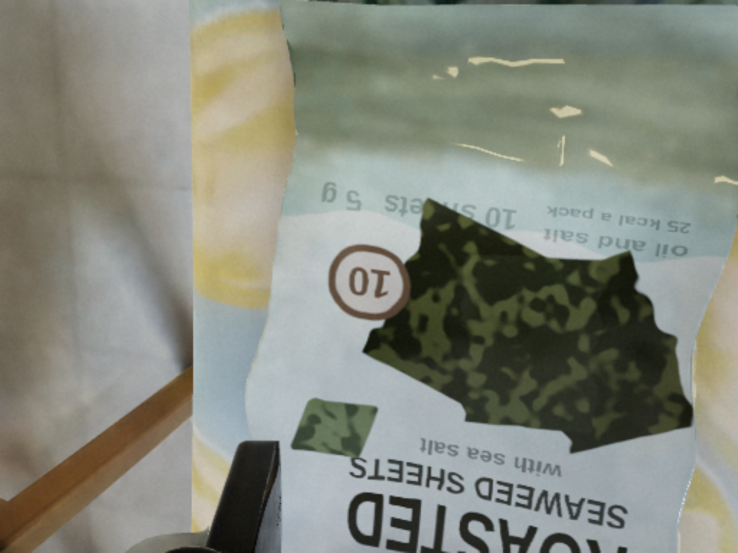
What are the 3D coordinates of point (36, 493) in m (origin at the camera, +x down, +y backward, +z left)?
(0.204, -0.820, 0.313)

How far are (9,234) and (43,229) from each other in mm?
56

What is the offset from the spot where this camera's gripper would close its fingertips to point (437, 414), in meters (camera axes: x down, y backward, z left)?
(-0.007, -0.005, 0.014)

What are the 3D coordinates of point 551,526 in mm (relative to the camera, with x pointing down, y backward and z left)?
(49, -170, -36)

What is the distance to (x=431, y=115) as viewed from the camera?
6.25 inches

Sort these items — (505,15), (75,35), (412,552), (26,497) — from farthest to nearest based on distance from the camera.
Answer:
(75,35) > (26,497) > (412,552) > (505,15)

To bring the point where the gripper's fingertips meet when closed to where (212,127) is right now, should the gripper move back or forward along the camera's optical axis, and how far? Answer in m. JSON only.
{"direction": "forward", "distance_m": 0.045}

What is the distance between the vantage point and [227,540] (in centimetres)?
11.8

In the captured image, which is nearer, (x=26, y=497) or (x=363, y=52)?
(x=363, y=52)

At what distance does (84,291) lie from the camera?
114.7 centimetres

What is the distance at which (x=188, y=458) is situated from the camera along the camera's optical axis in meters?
1.16

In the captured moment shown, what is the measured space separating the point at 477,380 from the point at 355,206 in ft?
0.13

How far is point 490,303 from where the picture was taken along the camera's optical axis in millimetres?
159

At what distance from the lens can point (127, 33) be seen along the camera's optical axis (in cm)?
104.0

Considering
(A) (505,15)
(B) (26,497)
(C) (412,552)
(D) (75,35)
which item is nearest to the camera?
(A) (505,15)

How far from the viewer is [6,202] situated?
1.15 meters

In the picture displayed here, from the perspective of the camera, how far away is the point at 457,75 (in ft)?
0.53

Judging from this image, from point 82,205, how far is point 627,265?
1.05 meters

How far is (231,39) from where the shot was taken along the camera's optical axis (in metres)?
0.20

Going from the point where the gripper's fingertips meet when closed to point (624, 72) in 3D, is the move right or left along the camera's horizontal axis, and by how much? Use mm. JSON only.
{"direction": "right", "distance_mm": 19}

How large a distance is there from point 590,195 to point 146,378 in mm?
1067

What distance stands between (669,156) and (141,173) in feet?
3.27

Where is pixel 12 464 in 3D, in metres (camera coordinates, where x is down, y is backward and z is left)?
(0.271, -1.256, 0.514)

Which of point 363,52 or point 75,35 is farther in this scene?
point 75,35

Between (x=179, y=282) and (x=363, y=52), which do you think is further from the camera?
(x=179, y=282)

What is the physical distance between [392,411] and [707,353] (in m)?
0.07

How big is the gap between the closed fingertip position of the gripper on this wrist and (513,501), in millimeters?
12
